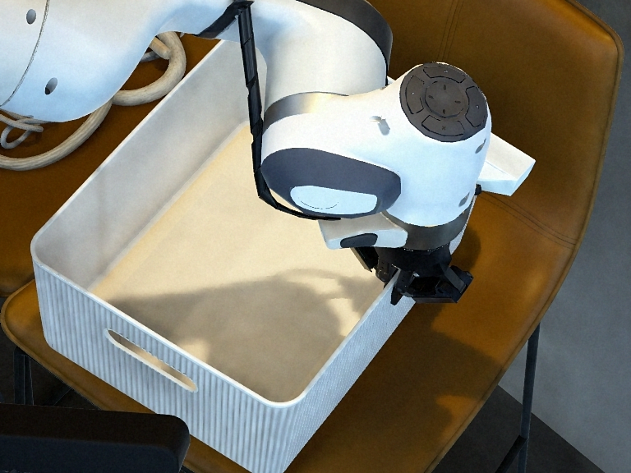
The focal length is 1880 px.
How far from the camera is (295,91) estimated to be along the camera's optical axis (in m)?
1.47

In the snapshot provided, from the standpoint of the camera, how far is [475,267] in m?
1.95

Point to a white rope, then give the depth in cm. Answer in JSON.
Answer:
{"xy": [32, 164], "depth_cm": 200.4}

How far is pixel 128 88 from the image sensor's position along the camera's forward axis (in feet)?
6.84

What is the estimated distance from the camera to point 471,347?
6.200ft

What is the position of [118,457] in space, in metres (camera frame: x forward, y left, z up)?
(1.128, 0.118, -0.133)

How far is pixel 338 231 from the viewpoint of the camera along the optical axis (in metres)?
1.55

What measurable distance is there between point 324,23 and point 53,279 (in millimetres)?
376

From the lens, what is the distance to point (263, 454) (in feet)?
5.61

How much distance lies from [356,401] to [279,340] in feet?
0.32

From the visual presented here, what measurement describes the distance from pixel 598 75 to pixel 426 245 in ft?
1.12

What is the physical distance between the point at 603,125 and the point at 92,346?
54.2 centimetres

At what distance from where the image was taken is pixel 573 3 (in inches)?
71.20

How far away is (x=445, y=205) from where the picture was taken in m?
1.51

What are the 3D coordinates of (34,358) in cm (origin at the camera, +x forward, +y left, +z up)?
(187.3, 28.0, -12.1)

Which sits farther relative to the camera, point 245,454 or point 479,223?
point 479,223

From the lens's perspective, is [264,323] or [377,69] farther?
[264,323]

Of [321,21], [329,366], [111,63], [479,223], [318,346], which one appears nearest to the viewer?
[111,63]
